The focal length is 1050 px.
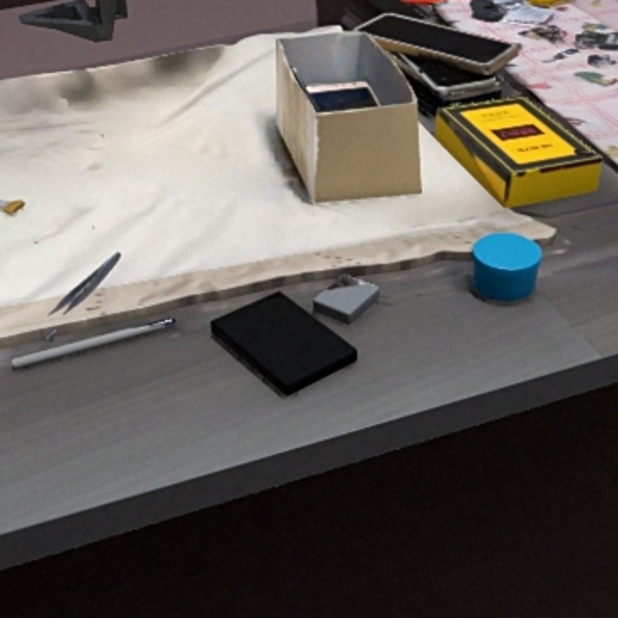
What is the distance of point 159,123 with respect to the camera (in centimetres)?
111.4

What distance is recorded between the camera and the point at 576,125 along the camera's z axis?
107.3 cm

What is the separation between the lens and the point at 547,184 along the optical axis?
956mm

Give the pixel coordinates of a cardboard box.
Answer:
[351,165]

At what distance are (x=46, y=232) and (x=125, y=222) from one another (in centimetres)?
6.7

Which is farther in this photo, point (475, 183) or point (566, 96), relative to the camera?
point (566, 96)

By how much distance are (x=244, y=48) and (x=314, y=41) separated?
23.7cm

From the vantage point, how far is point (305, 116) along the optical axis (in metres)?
0.95

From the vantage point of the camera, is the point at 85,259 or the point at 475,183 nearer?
the point at 85,259

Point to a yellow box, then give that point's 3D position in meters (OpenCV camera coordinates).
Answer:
[542, 167], at (0.214, -0.130, 0.945)

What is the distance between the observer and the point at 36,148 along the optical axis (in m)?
1.07

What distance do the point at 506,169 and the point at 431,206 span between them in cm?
7.7

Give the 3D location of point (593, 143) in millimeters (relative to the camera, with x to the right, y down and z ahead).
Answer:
(289, -168, 1041)

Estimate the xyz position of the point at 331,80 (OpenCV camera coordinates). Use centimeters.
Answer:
(2.3, -24.0, 109.1)

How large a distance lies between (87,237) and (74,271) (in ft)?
0.18

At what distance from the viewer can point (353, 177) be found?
95.7 centimetres

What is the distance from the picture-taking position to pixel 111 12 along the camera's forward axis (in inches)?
42.20

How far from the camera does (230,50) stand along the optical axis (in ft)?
4.17

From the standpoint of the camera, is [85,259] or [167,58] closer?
[85,259]

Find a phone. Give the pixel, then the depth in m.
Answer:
[484, 53], 1.119 m
